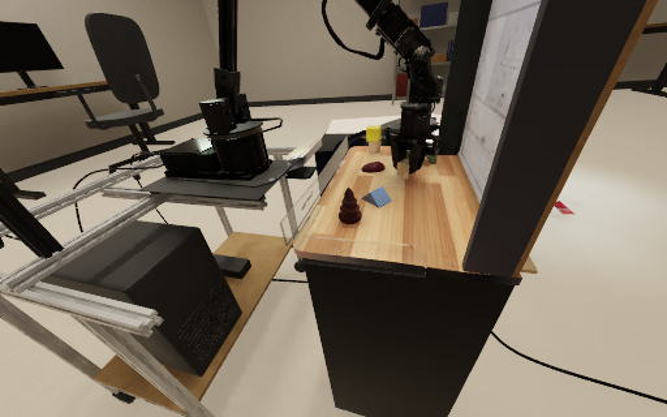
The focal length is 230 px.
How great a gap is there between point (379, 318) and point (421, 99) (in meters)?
0.323

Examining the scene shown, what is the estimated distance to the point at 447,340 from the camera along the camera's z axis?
0.320m

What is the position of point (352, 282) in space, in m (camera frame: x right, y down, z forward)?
(0.025, 0.096, 0.304)

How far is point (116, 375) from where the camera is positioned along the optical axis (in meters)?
0.536

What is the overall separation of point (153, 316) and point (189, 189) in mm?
231

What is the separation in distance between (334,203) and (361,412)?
1.742 ft

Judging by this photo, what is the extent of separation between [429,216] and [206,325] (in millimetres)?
516

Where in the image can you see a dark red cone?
(351, 216)

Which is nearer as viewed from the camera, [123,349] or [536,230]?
[536,230]

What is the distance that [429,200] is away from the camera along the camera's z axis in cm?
36.7

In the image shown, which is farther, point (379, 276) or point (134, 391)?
point (134, 391)

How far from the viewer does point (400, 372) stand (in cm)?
40.2

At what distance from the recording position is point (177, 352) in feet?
1.493

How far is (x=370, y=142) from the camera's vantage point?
54.1cm

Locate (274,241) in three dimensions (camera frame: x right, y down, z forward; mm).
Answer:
(-225, 126, 887)

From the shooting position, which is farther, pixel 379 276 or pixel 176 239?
pixel 176 239

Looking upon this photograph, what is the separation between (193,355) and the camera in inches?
19.14

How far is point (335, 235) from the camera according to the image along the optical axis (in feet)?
1.034

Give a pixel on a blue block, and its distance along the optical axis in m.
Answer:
[373,197], 0.361 m
